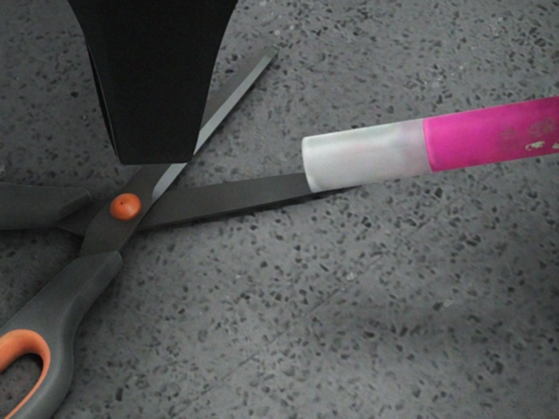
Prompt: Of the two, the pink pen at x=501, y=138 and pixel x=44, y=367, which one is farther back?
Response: pixel x=44, y=367

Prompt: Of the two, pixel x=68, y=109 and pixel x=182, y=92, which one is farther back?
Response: pixel x=68, y=109

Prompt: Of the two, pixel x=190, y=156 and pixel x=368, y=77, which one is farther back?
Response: pixel x=368, y=77

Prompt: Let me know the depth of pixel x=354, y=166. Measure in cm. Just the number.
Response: 53.5

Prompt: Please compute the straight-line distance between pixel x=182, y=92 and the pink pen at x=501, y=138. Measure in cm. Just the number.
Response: 8.5

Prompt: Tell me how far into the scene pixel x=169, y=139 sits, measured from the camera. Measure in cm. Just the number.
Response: 52.5

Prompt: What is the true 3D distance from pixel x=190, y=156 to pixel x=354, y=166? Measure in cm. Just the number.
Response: 4.4

